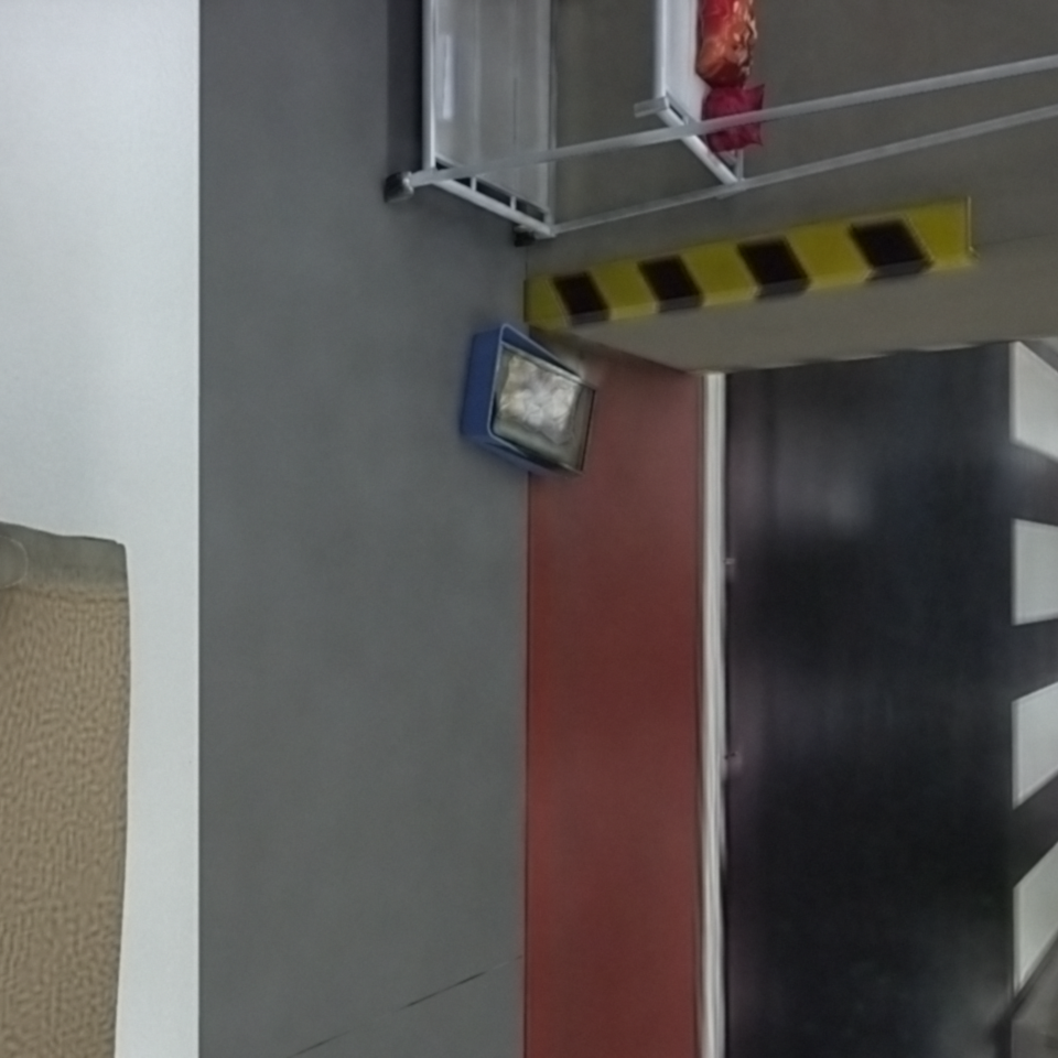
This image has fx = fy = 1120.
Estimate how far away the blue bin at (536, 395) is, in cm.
211.1
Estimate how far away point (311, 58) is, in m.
1.736
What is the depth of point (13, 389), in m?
0.444
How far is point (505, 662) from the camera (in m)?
2.128
